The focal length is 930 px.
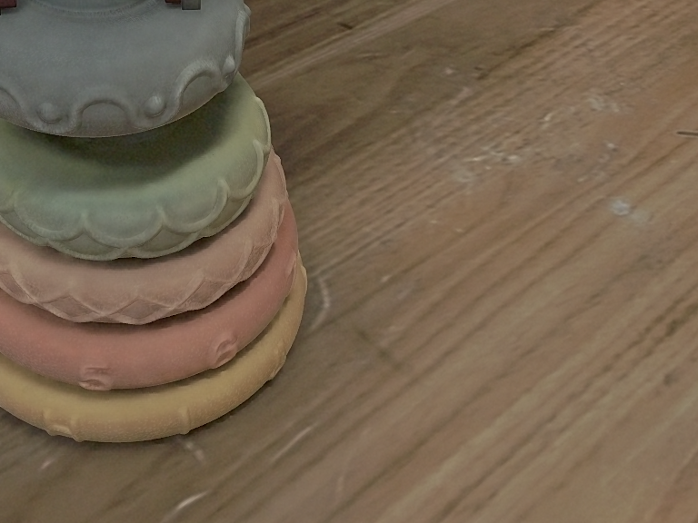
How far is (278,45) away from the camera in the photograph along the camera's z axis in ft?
1.129

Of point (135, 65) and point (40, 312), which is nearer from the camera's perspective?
point (135, 65)

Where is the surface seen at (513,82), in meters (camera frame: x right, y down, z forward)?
(0.061, -0.066, 0.344)

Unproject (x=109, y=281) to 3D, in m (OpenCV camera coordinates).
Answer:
(-0.051, 0.004, 0.197)

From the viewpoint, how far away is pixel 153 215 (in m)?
0.189

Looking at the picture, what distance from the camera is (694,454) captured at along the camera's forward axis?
0.803ft

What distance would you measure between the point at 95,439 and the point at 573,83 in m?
0.219

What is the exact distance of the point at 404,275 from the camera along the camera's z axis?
276mm

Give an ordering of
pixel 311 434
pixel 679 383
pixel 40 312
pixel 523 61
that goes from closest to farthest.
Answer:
pixel 40 312 → pixel 311 434 → pixel 679 383 → pixel 523 61

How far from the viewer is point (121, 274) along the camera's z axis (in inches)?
7.79

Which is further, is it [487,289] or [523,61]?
[523,61]

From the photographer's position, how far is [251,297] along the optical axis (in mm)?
220

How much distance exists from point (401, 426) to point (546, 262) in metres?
0.077

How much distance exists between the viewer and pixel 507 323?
268 mm

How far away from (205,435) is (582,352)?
0.353 ft

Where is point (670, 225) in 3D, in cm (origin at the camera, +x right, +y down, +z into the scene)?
(10.4, -1.2, 30.2)

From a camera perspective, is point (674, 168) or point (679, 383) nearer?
point (679, 383)

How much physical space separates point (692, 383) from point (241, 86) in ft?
0.488

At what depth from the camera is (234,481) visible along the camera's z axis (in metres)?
0.226

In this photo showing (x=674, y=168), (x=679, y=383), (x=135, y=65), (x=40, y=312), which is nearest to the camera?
(x=135, y=65)

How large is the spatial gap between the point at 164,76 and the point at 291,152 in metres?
0.139

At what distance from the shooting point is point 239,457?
231mm

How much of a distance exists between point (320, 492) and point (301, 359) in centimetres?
4.0
